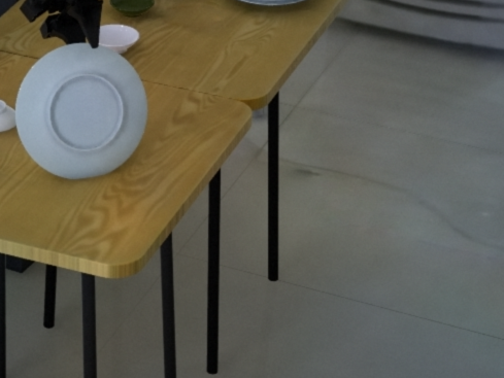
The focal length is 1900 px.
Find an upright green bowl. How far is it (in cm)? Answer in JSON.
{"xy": [135, 0], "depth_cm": 381.8}
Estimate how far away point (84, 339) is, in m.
3.225
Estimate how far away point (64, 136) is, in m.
3.185
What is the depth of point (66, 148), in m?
3.190
